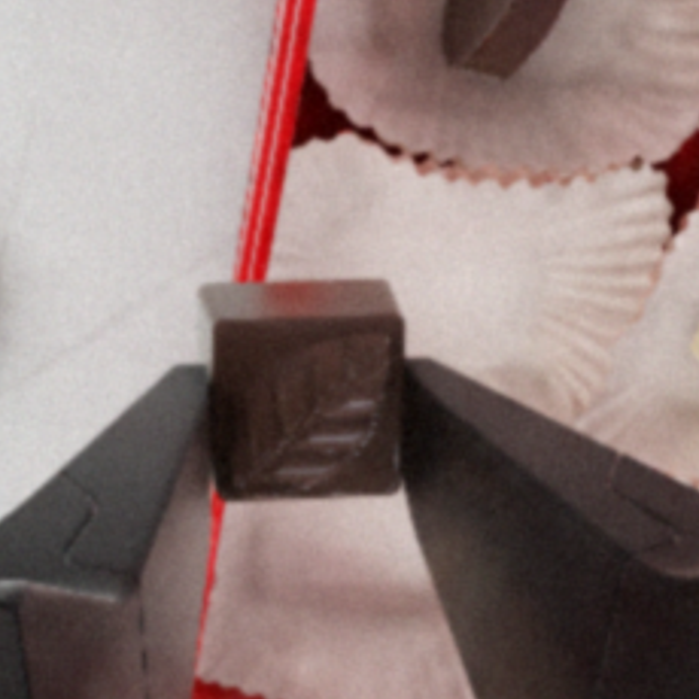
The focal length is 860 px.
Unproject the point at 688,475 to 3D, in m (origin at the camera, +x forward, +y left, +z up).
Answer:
(0.197, -0.072, -0.027)

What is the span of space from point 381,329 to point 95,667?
6.0 cm

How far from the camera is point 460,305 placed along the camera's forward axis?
20.1 cm

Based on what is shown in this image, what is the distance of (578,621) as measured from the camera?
0.224ft

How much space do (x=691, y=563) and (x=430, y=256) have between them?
5.56 inches

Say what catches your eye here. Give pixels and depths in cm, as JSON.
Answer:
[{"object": "dark brown chocolate", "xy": [275, 423], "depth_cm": 9.8}]

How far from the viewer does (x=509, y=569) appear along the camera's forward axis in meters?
0.079

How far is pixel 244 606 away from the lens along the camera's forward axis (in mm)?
214

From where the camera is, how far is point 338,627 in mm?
219

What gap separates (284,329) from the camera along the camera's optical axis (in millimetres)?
98

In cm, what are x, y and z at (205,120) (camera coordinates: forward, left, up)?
(18.4, 3.2, 5.0)

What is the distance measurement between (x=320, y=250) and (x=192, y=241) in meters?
0.029

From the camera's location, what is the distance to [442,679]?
21.4cm

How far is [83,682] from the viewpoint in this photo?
4.3 cm
